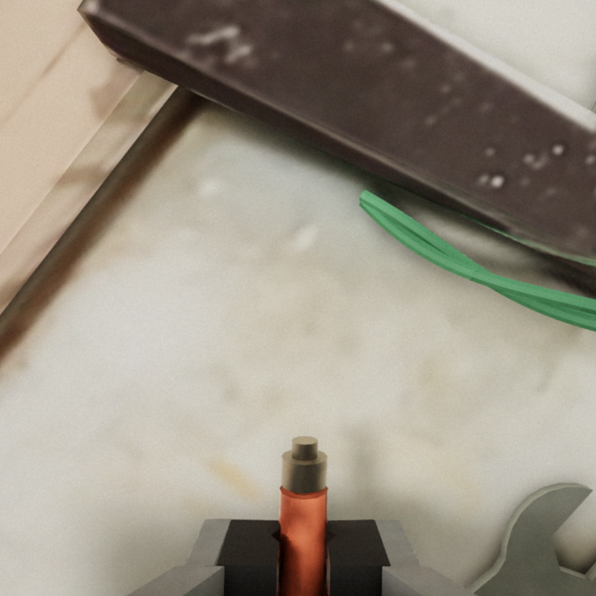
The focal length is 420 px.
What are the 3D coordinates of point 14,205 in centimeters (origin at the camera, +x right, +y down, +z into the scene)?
(-7.1, -2.4, 10.8)

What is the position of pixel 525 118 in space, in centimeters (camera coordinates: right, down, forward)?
(5.7, -4.5, 10.2)

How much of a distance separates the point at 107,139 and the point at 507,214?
0.107 m

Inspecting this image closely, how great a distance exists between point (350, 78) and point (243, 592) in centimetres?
10.4

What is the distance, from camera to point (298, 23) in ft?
0.313

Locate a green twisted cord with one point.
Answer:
(417, 240)

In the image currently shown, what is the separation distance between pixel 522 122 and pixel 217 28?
3.03 inches

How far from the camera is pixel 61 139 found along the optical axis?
10.8 centimetres

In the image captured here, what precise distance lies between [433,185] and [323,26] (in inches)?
1.80

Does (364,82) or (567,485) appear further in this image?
(567,485)

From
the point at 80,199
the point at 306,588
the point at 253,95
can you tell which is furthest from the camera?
the point at 80,199

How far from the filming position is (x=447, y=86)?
3.93 inches

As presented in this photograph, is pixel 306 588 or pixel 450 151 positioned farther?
pixel 450 151

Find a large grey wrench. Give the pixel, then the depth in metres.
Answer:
(523, 588), 0.120 metres

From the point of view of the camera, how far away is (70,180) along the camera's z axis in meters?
0.112

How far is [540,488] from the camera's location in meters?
0.123

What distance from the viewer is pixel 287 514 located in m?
0.076

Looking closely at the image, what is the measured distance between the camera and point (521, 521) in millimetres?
120

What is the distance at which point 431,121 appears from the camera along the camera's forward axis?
0.327 ft
